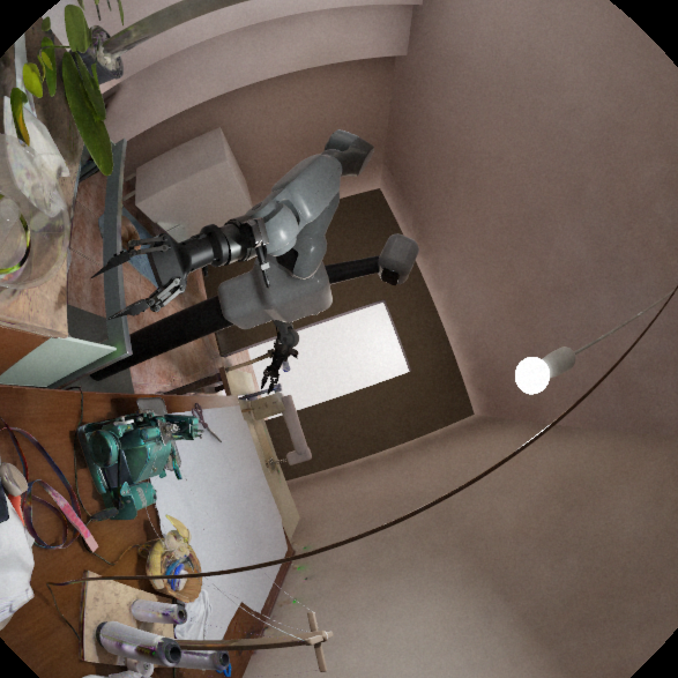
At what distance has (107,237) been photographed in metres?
0.560

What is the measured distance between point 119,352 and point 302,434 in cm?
137.4

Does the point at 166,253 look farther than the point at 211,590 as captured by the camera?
No

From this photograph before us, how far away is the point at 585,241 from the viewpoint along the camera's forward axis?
1077 millimetres

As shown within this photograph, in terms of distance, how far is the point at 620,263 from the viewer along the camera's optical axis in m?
0.900

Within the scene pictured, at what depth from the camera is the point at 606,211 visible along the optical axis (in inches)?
34.43

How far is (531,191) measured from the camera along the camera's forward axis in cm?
130.2

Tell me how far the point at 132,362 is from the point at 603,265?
6.928 ft

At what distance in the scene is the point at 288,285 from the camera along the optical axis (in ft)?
3.085

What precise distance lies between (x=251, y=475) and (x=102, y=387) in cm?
81.2

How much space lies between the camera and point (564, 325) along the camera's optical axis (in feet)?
4.680

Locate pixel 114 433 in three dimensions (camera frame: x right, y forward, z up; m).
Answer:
(-0.425, 0.450, -0.177)

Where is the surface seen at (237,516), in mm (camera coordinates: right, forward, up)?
(-383, 970, -669)

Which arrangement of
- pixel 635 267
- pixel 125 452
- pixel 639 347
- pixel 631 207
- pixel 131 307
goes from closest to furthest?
pixel 131 307, pixel 125 452, pixel 631 207, pixel 635 267, pixel 639 347

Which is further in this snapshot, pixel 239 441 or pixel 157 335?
pixel 239 441

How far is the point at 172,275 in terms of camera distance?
38.1 cm

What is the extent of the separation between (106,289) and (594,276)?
6.048 feet
